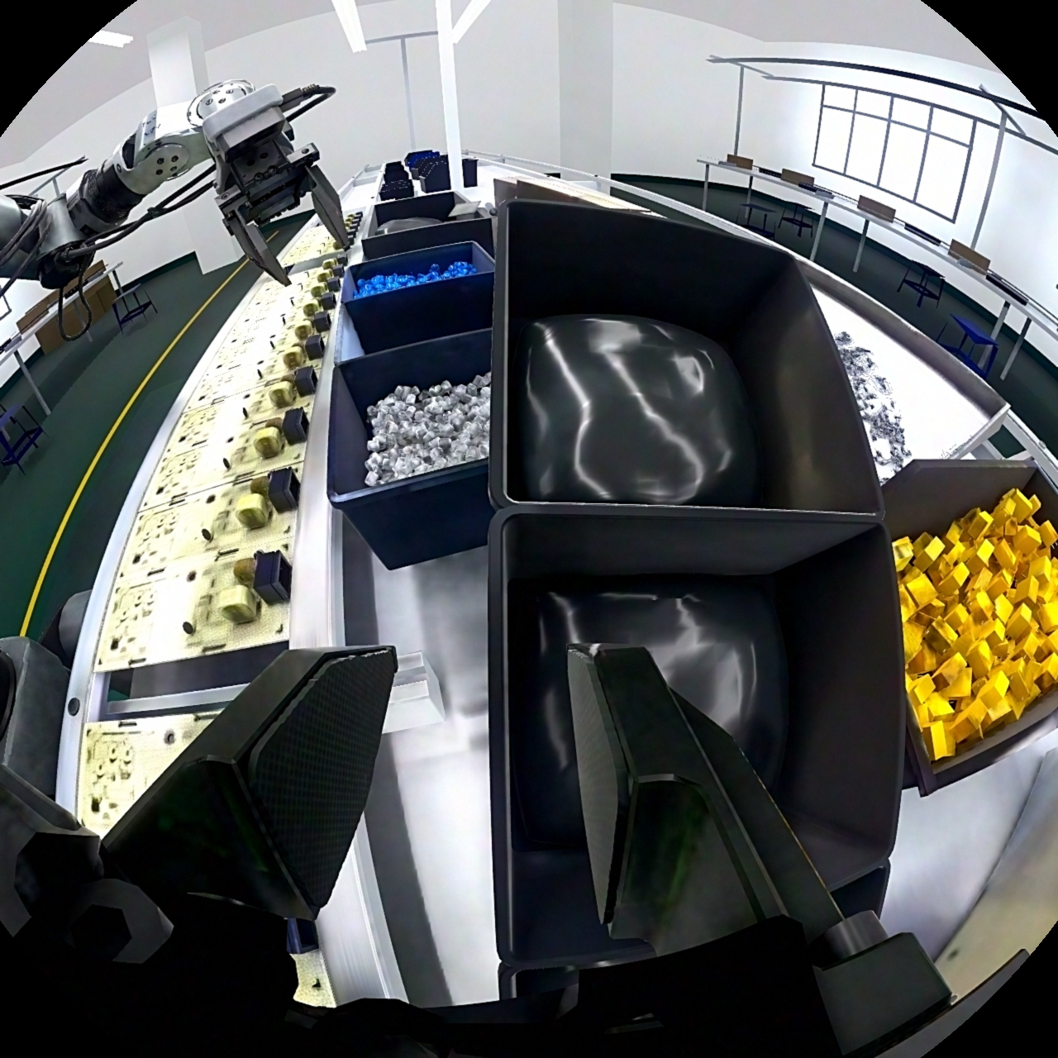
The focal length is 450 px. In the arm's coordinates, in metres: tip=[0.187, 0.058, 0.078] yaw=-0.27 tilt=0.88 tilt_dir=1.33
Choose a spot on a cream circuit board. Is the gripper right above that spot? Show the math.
Cream circuit board: pixel (250, 551)
Spot straight below the gripper: (487, 677)
Gap right in the picture ≈ -0.153 m
Gap up in the picture ≈ 0.098 m
Picture right, in the arm's axes = (cos(yaw), sin(yaw)) = (cos(-0.27), sin(-0.27)) = (0.964, -0.267)
Picture up, in the arm's axes = (-sin(yaw), cos(yaw)) = (0.267, 0.964)
Move = gap right × picture right + gap up × picture up = -0.153 × (0.964, -0.267) + 0.098 × (0.267, 0.964) = (-0.121, 0.135) m
Target = tip + move = (0.187, 0.058) + (-0.121, 0.135) = (0.066, 0.193) m
Length of the move = √((-0.121)² + 0.135²) = 0.181 m
Lined up (within 0.02 m)? 0.181 ≥ 0.02, so no
